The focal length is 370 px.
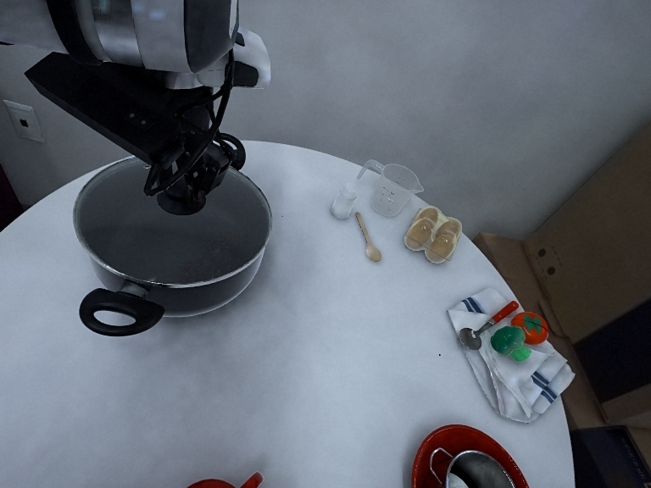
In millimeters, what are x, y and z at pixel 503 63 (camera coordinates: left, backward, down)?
(-412, -863, -420)

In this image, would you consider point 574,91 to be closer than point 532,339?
No

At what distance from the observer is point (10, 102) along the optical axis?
1.00m

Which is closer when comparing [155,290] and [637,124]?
[155,290]

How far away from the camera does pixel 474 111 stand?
955mm

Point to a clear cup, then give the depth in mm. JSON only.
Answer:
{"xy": [393, 180], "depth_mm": 804}

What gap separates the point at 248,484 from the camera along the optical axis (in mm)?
370

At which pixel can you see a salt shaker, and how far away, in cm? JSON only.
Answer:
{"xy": [343, 202], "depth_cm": 72.0}

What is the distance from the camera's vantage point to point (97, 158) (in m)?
1.14

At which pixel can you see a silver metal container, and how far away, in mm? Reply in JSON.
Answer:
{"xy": [479, 466], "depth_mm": 470}

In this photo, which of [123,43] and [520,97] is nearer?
[123,43]

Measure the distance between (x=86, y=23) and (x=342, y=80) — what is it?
79.4cm

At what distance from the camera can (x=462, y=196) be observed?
1.17 m

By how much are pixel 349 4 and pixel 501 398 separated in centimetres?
80.8

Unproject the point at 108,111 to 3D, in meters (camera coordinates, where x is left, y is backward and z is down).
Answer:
(0.168, -0.288, -0.103)

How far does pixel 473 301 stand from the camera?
68.7 centimetres

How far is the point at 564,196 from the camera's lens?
114.3cm

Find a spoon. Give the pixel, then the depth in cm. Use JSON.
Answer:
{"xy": [510, 307], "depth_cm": 70.5}

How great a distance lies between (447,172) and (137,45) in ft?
3.33

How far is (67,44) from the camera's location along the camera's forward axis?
200mm

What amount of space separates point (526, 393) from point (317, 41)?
32.39 inches
